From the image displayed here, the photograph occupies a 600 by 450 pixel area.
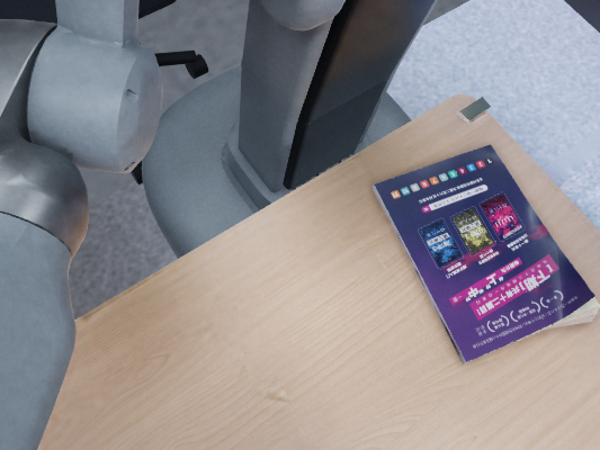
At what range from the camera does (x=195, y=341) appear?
29.30 inches

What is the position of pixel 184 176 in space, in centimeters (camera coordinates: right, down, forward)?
(-22.2, -9.4, 118.5)

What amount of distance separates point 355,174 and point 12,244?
0.571 metres

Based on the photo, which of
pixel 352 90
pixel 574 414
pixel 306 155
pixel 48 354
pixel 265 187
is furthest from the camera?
pixel 265 187

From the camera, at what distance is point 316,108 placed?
0.816 m

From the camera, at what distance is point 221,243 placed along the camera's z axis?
31.40 inches

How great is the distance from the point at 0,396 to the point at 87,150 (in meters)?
0.158

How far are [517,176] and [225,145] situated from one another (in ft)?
1.891

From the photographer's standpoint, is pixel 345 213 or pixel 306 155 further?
pixel 306 155

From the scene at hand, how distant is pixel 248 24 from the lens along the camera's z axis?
0.768 metres

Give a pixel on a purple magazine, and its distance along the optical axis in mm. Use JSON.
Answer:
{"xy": [465, 273], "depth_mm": 785}

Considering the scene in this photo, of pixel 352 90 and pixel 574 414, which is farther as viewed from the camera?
pixel 352 90

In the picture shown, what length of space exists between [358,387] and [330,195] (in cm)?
25.7

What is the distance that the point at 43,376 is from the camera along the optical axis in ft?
1.086

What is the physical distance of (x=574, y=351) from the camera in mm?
759

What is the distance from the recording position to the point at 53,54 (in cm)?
38.0

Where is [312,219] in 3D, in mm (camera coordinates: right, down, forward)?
(17, -7, 817)

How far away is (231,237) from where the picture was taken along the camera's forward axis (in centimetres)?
80.1
